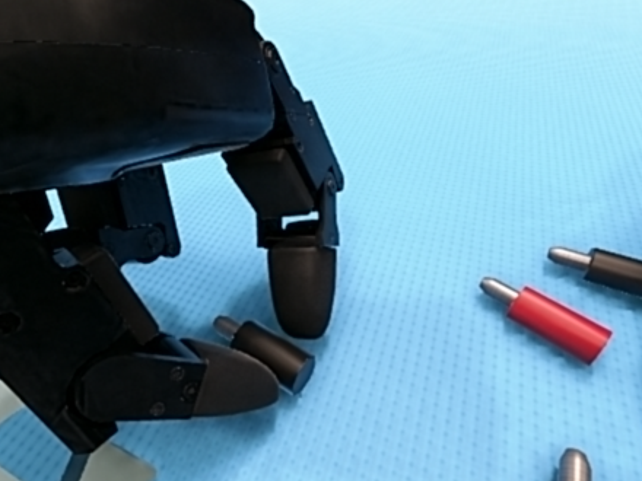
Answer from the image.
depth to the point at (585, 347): 12.5 centimetres
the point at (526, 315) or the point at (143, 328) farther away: the point at (526, 315)
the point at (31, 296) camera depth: 6.9 centimetres
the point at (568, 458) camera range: 10.4 centimetres
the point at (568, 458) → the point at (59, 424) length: 12.1 centimetres
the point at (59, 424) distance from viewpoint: 7.4 centimetres
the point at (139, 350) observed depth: 8.6 centimetres
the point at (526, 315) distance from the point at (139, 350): 12.0 centimetres
